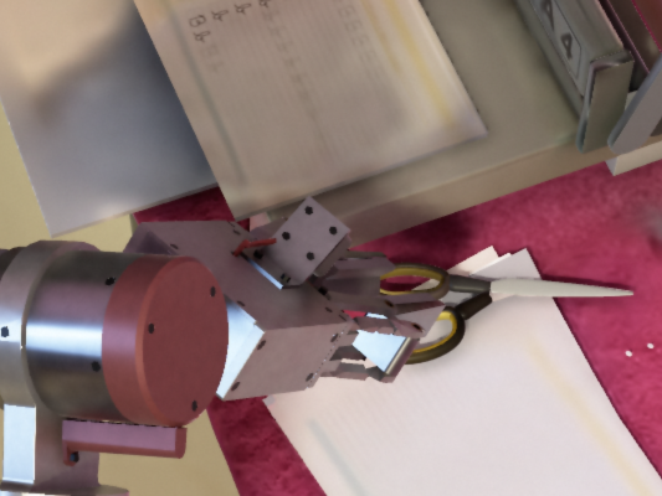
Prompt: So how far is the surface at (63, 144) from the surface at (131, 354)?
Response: 2ft.

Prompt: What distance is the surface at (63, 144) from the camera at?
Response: 5ft.

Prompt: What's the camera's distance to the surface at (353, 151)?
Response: 5ft.

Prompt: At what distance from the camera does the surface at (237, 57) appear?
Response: 5ft.

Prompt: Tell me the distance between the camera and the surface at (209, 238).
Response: 4ft.

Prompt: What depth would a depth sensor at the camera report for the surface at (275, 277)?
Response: 4ft.

